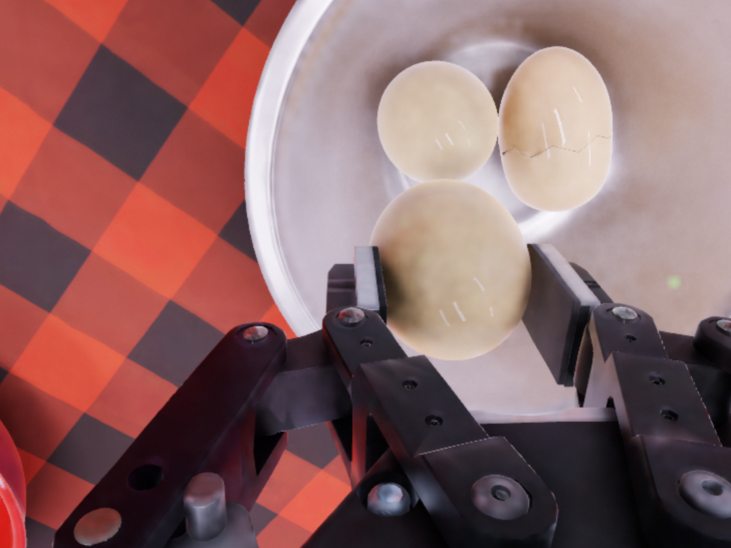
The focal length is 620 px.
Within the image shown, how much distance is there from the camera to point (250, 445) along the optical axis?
10.9cm

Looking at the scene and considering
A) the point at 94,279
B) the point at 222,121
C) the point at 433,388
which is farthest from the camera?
the point at 94,279

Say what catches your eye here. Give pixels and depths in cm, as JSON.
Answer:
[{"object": "egg", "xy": [449, 292], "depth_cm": 14.5}]

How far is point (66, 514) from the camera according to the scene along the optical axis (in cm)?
34.9

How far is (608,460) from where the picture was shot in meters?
0.09

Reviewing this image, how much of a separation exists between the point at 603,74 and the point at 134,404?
0.27 meters

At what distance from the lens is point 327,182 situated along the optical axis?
251 millimetres

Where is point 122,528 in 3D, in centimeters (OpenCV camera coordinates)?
(-3.0, 3.2, 7.8)

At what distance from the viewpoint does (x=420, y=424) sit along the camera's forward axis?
91mm

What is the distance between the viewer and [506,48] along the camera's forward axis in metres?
0.26

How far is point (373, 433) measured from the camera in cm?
10.4

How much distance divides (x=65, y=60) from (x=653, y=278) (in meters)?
0.26

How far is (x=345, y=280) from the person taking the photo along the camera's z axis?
152mm

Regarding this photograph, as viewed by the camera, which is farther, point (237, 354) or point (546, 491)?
point (237, 354)

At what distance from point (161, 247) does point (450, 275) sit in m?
0.18

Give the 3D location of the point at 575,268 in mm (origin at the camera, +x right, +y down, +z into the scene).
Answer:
(54, -1, 161)

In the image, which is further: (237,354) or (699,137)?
(699,137)

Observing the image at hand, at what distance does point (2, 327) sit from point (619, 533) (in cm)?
30.1
